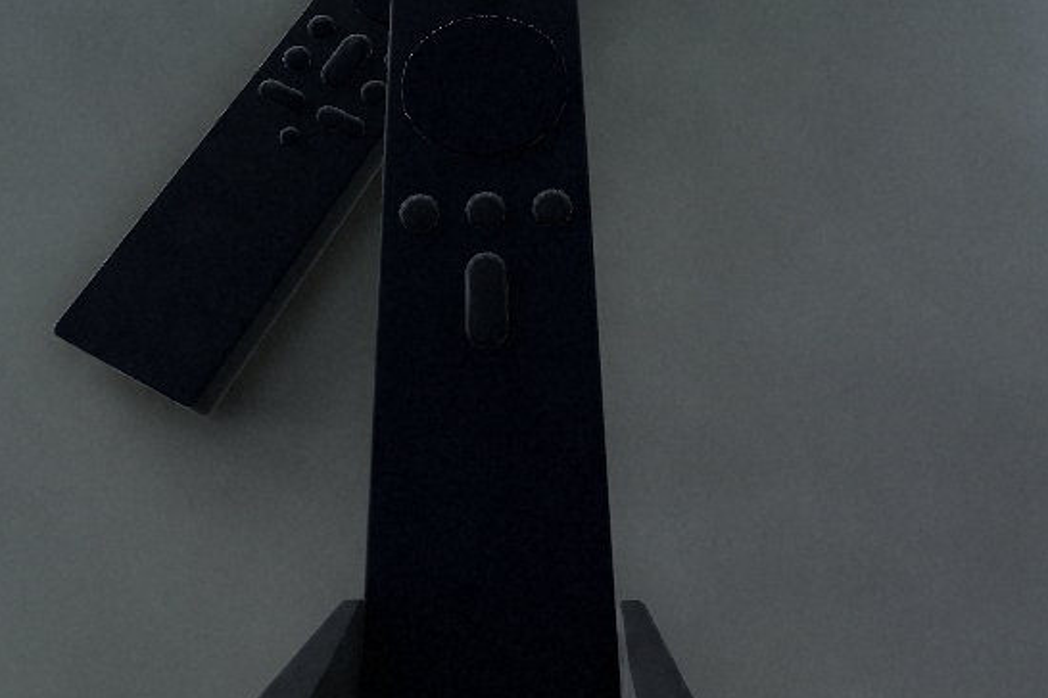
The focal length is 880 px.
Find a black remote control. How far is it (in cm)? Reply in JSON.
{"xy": [480, 599], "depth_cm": 12.8}
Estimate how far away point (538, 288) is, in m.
0.148
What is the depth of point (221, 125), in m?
0.215
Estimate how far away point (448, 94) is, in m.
0.162
